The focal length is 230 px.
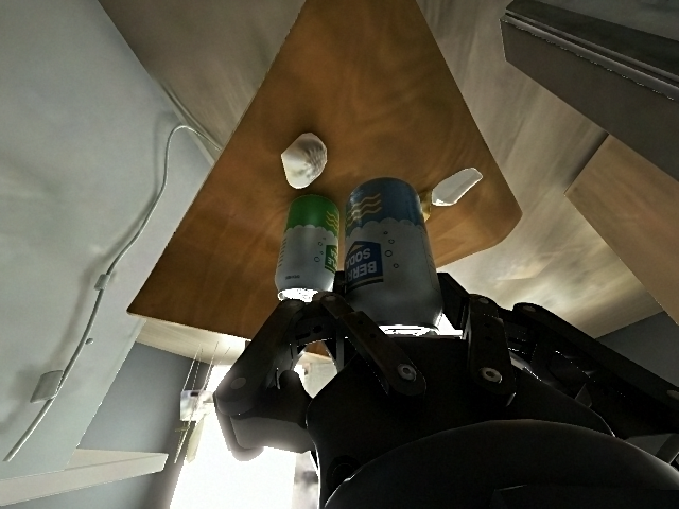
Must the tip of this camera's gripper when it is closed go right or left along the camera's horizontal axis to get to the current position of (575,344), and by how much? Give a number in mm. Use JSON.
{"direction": "right", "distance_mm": 54}

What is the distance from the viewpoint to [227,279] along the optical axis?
0.367 meters

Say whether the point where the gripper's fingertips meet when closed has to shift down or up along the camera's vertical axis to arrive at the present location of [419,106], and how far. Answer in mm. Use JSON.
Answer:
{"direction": "up", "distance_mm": 148}

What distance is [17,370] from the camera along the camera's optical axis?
0.379m

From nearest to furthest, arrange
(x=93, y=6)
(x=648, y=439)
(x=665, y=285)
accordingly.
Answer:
(x=648, y=439), (x=93, y=6), (x=665, y=285)

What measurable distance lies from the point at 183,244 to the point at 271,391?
0.325m

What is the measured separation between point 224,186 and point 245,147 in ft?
0.210

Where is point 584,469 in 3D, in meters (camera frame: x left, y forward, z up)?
(-0.032, 0.030, -0.028)

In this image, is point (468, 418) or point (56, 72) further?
point (56, 72)

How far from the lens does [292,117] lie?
197 mm

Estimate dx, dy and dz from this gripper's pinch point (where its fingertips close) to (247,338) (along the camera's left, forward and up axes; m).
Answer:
(0.178, 0.182, -0.111)

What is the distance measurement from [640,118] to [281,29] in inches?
28.36

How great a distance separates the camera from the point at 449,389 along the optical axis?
7.1cm

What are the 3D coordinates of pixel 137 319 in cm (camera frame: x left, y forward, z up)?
(51.1, 57.4, -16.5)

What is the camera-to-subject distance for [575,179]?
91.1 cm

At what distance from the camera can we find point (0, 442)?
1.172 feet

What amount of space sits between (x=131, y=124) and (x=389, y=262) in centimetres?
81.8

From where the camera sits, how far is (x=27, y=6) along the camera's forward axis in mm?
424

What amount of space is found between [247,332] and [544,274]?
74.76 inches

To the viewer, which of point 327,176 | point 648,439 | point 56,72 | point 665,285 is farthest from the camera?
point 665,285

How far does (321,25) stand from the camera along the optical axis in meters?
0.151

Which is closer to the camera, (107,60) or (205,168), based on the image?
(107,60)

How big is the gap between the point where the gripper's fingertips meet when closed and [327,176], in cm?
14.2

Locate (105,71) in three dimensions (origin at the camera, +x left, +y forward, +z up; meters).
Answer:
(0.564, 0.546, 0.441)

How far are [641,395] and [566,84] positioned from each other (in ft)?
1.761

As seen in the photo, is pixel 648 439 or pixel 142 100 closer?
pixel 648 439

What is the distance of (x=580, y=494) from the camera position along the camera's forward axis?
0.026 meters
